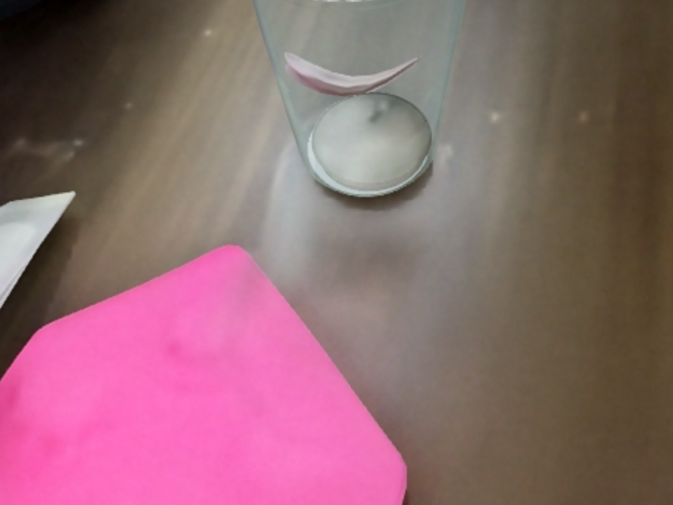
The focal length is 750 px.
1. Distance of the pink octagonal slab at (243, 424) from the lens?
6.2in
2. Distance of point (51, 216) from the lens?
7.5in
3. Distance of point (37, 399) from the lens?
6.4in
4. Distance of point (142, 436) from the lens?
6.2in
5. Distance of point (207, 427) from the lens?
6.2in
6. Distance of point (33, 205) from the lens?
7.8in
7. From this vantage point, how far off is point (349, 427)?
6.1in
